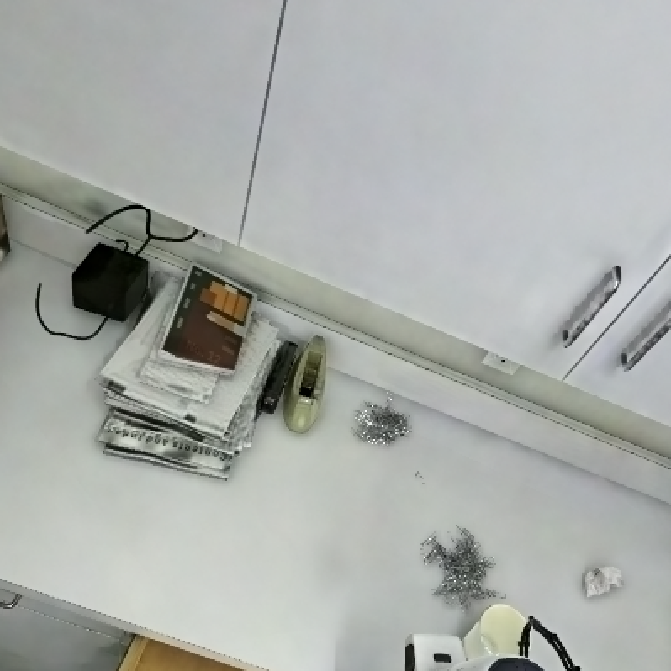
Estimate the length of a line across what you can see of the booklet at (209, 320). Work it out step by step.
Physical size ≈ 12.7 cm
Endpoints: (174, 309), (246, 332)
Size in pixels = √((246 - 174)² + (332 - 309)²) = 76 px
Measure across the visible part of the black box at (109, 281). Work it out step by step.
Physical size ≈ 12.6 cm
Endpoints: (99, 314), (120, 249)
Size in pixels = √((120 - 99)² + (314 - 249)²) = 68 px
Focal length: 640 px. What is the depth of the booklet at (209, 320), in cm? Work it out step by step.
Depth = focal length · physical size / size in pixels = 640 · 12.7 / 76 = 106.9 cm
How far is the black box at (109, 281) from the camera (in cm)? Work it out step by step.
Depth = focal length · physical size / size in pixels = 640 · 12.6 / 68 = 118.6 cm
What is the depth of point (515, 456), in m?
1.328
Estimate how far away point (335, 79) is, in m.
0.583
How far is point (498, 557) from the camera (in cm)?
117.1
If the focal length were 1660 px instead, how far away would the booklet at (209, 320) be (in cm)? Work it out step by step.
Depth = focal length · physical size / size in pixels = 1660 · 12.7 / 76 = 277.4 cm
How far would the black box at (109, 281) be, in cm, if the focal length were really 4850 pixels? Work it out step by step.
Depth = focal length · physical size / size in pixels = 4850 · 12.6 / 68 = 898.7 cm
